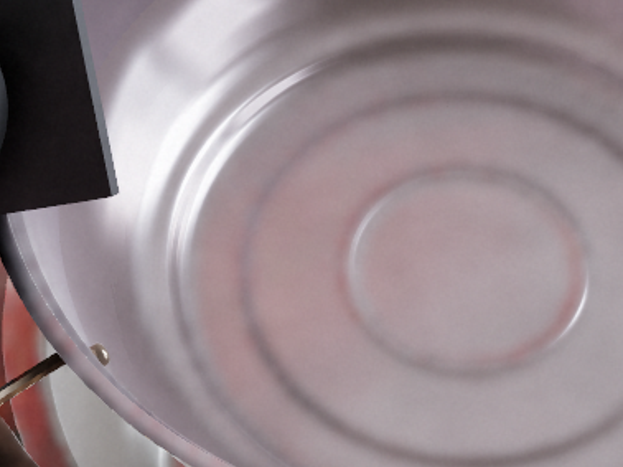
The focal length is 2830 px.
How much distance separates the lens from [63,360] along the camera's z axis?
73.6cm

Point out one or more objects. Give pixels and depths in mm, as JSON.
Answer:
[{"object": "silver metal pot", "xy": [399, 312], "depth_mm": 799}]

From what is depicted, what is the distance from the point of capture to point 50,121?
2.356 ft

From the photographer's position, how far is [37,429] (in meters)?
0.863

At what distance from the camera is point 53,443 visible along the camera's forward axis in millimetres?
862

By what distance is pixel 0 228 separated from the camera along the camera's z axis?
29.86 inches
